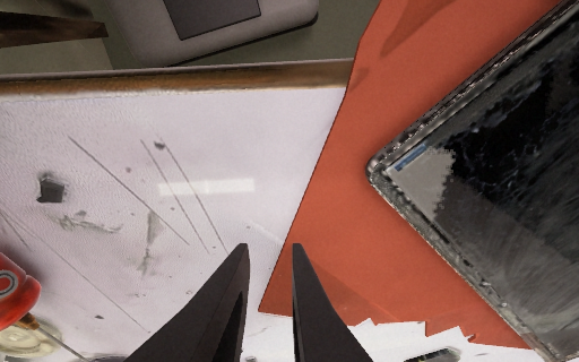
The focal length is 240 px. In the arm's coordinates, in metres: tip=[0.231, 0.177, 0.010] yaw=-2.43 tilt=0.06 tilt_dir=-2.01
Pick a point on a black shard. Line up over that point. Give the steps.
Black shard: pixel (50, 186)
Going straight down, the gripper lands at: (271, 202)
Error right in the image ≈ -0.095 m
Error up in the image ≈ 0.014 m
Image right, in the arm's axes = (cos(yaw), sin(yaw)) = (cos(-2.43), sin(-2.43)) = (-0.757, -0.653)
Image up, in the arm's axes = (-sin(yaw), cos(yaw)) = (0.653, -0.757)
Move = error right × image right + error up × image up = -0.095 × (-0.757, -0.653) + 0.014 × (0.653, -0.757) = (0.081, 0.051) m
Goal = tip + move = (0.231, 0.177) + (0.081, 0.051) = (0.312, 0.228) m
Length of the move = √(0.081² + 0.051²) = 0.096 m
Lined up before the move (within 0.02 m)? 0.096 ≥ 0.02, so no
